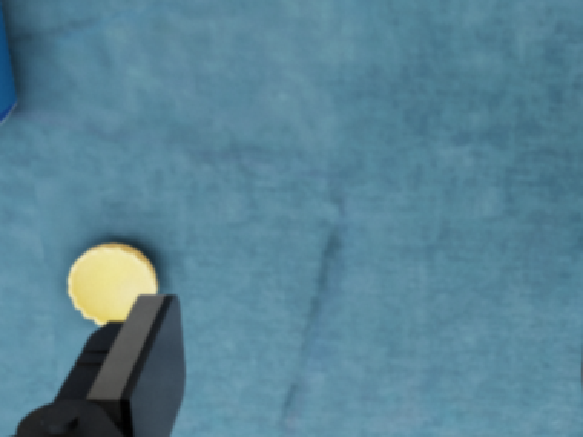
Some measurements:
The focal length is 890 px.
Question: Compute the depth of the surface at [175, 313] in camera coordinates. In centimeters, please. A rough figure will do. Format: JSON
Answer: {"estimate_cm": 17}

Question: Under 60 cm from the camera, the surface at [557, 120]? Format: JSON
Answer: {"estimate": true}

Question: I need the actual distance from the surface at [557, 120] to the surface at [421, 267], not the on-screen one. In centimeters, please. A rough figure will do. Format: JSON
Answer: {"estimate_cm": 11}

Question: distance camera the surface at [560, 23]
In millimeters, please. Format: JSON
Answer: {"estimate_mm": 430}

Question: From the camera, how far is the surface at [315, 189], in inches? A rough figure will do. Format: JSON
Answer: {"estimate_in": 18}

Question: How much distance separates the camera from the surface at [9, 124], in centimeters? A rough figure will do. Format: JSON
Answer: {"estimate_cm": 47}

